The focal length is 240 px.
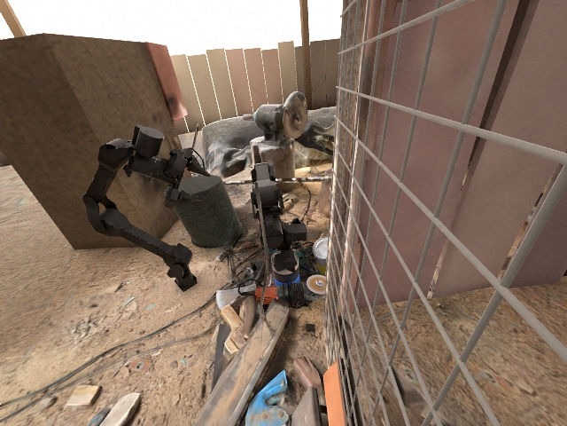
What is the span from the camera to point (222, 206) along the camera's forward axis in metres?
1.046

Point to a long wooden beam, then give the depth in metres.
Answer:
[230, 401], 0.540 metres

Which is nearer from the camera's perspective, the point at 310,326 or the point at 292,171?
the point at 310,326

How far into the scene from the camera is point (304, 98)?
4.175 ft

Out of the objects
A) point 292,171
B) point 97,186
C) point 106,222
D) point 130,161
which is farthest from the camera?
point 292,171

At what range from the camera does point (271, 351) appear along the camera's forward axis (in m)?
0.683

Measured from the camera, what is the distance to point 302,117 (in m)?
1.310

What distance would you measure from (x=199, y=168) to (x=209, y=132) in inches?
62.85

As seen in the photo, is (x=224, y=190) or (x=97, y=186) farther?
(x=224, y=190)

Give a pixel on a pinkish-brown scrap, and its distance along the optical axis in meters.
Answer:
(304, 369), 0.627 meters

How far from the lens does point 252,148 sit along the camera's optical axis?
4.713 feet

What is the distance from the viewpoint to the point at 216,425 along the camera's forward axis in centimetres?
50.4

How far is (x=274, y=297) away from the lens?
30.67 inches

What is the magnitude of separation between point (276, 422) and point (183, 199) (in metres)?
0.605

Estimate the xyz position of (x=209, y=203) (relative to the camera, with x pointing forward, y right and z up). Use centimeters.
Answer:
(99.4, -30.5, 3.8)

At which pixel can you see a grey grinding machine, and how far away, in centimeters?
(276,135), 133.6 centimeters

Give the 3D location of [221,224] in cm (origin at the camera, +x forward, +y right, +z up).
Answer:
(106.7, -27.6, -5.3)

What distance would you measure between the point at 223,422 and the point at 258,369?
5.02 inches

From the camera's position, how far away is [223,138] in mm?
2112

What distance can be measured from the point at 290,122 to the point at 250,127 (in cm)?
100.6
